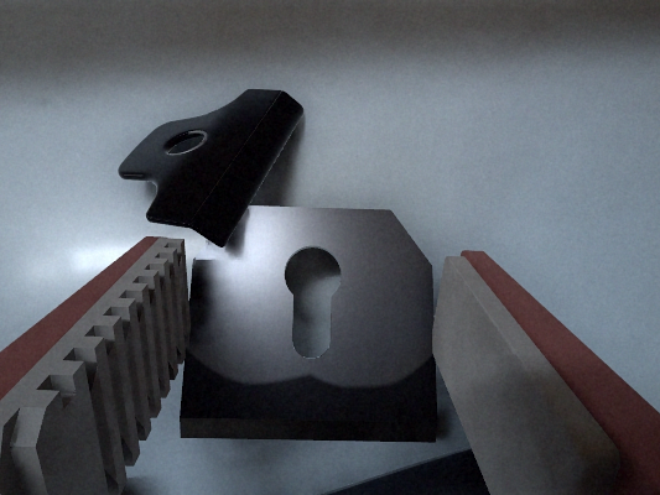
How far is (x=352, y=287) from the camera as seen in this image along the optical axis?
0.08 m

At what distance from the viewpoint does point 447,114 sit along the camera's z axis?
10.3 cm

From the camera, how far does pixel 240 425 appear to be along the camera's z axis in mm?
72

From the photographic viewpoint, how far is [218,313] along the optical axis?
76 millimetres

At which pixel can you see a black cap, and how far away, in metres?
(191, 181), 0.077 metres

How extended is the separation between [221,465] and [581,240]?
9.1cm

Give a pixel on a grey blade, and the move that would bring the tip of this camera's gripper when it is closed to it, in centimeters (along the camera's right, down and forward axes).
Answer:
[353,401], offset (0.7, 1.8, 0.0)

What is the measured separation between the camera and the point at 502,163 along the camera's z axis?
0.10 meters

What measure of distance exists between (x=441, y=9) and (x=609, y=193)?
60 millimetres

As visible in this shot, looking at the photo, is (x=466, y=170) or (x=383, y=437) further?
(x=466, y=170)

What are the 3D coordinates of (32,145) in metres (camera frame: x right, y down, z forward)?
(-0.068, -0.023, 0.097)

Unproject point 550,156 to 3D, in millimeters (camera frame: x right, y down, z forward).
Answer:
(51, -21, 102)

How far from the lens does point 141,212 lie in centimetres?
9.5

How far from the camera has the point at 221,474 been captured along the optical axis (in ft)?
0.28

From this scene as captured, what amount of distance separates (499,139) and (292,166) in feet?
0.16

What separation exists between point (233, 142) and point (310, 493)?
0.232 ft

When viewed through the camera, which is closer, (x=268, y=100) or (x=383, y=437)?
(x=383, y=437)

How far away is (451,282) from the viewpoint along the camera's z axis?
0.07 meters
